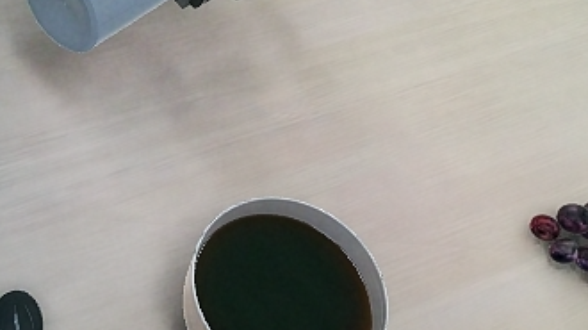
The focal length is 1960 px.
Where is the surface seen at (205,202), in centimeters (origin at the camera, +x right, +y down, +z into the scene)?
(-5.1, 2.2, 115.2)

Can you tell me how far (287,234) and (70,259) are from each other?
0.122m

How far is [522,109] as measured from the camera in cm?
128.1

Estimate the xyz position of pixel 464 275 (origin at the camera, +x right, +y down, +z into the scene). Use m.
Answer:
(0.104, 0.068, 1.197)

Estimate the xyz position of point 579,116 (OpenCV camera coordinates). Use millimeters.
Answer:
(190, -32, 1297)

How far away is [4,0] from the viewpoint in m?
1.168

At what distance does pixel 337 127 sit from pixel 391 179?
0.151ft

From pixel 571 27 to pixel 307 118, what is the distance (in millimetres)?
228

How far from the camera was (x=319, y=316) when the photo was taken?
1090 mm

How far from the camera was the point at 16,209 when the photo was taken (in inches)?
43.39

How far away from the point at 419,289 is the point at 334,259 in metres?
0.088

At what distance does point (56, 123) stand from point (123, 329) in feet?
0.431

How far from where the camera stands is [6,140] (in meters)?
1.122

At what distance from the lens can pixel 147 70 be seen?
3.879ft

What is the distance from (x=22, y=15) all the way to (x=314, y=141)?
0.191 meters

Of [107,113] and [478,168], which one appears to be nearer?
[107,113]

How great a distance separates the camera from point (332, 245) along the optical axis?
1.117 meters

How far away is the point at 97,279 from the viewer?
1100mm

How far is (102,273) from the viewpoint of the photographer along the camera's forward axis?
110.3 cm
